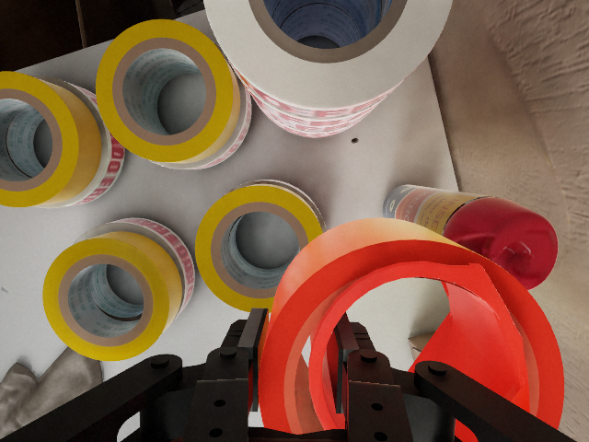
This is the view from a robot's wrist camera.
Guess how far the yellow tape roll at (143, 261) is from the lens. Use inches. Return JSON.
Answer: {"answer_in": 14.5}
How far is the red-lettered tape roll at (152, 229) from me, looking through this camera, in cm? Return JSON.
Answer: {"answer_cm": 41.2}
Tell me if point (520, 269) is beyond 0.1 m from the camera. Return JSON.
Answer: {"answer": true}
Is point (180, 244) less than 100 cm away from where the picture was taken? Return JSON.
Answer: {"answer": true}
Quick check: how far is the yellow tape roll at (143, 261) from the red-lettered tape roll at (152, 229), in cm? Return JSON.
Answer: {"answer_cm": 5.3}
